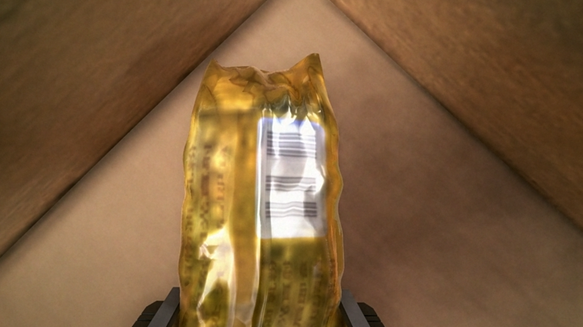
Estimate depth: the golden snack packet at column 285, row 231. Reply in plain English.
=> 124 millimeters.
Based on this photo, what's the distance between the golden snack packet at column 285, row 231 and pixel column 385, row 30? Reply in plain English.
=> Best guess: 129 millimeters.
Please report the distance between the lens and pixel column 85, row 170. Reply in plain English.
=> Close to 197 millimeters.
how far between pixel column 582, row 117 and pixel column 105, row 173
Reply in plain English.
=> Best guess: 208 millimeters.
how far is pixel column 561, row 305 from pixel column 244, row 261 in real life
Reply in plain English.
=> Somewhere around 181 millimeters.
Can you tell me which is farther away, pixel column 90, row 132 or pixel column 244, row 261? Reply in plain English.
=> I'd go with pixel column 90, row 132.
